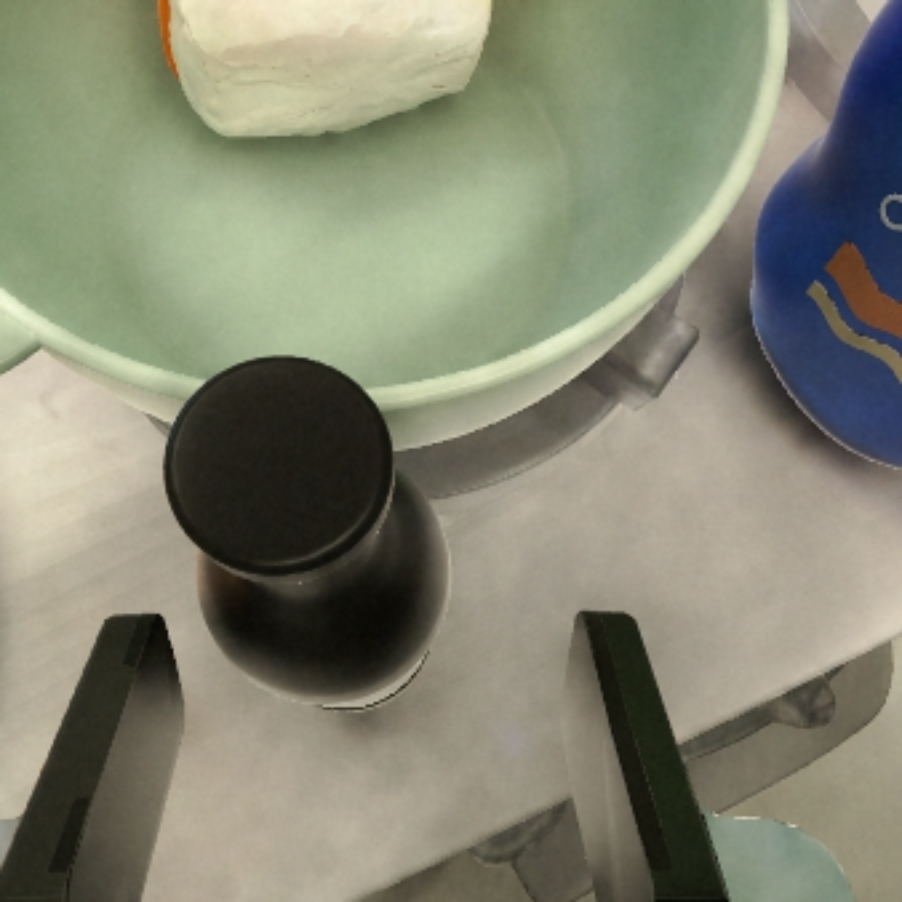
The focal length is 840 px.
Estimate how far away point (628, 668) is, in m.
0.09
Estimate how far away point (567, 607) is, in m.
0.17
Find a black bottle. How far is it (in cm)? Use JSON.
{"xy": [300, 556], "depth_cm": 5.8}
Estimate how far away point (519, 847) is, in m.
0.20
